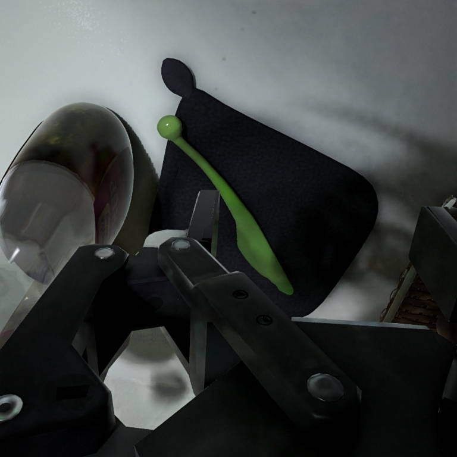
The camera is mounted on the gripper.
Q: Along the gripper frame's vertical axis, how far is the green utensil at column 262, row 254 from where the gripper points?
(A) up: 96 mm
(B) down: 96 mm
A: (B)
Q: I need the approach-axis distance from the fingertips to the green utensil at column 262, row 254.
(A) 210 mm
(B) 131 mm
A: (B)
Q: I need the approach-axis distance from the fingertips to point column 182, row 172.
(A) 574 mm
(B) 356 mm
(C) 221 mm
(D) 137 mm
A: (D)
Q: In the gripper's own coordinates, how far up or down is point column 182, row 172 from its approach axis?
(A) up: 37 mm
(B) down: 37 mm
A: (B)
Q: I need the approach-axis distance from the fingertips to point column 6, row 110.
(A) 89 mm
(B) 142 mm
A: (B)
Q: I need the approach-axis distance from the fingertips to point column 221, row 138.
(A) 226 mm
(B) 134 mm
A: (B)
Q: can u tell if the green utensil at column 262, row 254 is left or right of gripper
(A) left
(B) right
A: (A)
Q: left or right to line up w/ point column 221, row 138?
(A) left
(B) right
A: (A)
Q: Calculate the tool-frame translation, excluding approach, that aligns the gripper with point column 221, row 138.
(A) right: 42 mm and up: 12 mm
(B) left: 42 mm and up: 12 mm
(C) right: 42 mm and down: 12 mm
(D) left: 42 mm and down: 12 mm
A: (D)
